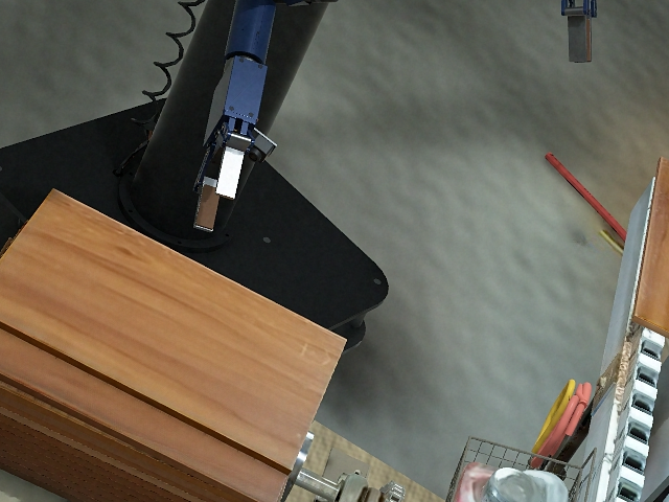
Query: Where along the depth axis is the brown wood panel at (117, 302), counting from the camera? Round it.
Result: It's about 1.8m away.
Query: Does pixel (249, 360) lie beyond 0.9m of the camera? Return a boolean.
Result: True
Query: please estimate depth for pixel (162, 289)
Round it.
Result: Looks like 1.9m.
Query: Tell me how far it is between pixel (241, 98) and the brown wood panel at (117, 302). Round it.
Result: I'd say 0.3m.
Query: Determine whether pixel (71, 254) is positioned at a distance of less than 3m from the camera. Return a boolean.
Result: True
